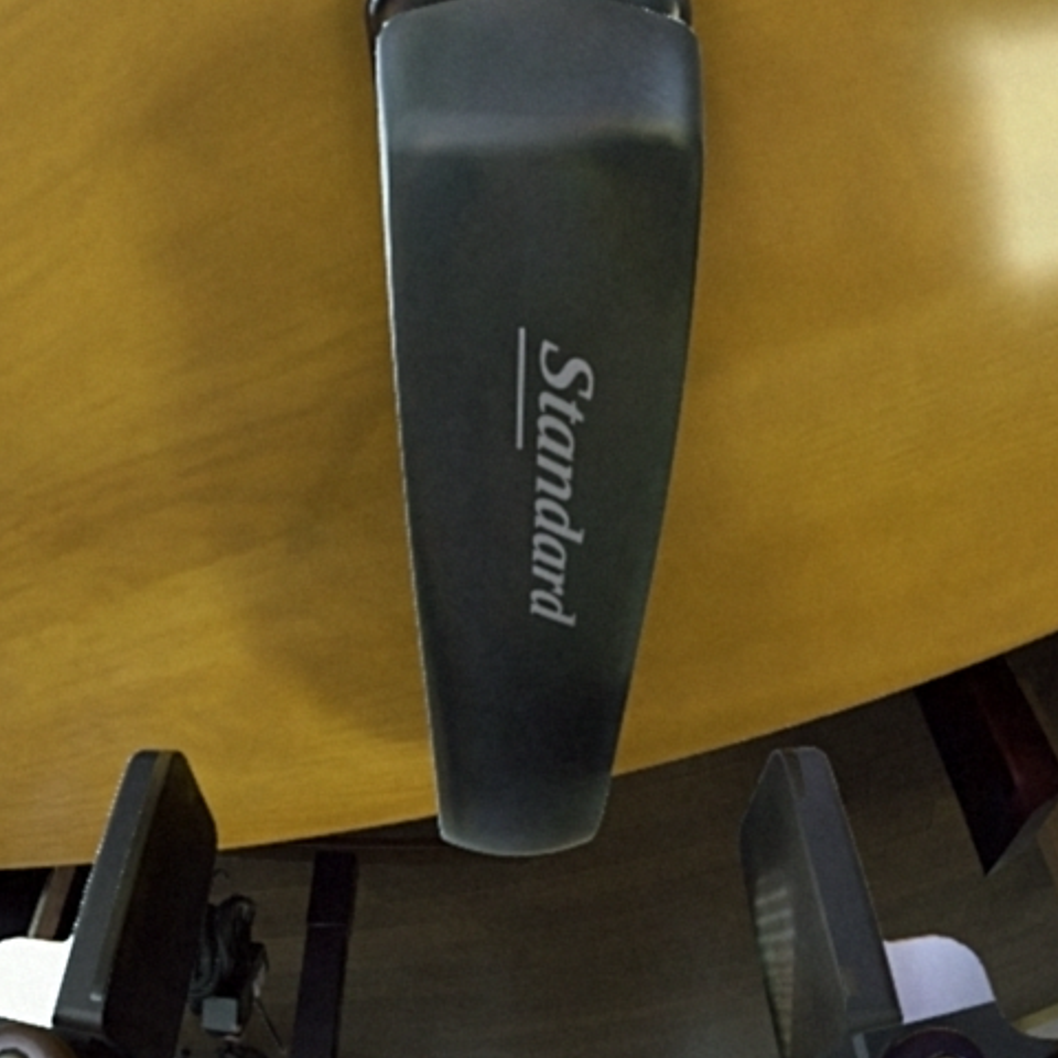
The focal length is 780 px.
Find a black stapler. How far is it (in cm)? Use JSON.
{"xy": [483, 31], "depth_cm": 6.4}
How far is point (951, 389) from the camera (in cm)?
12.9
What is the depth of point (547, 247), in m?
0.063
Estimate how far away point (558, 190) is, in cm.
6.1
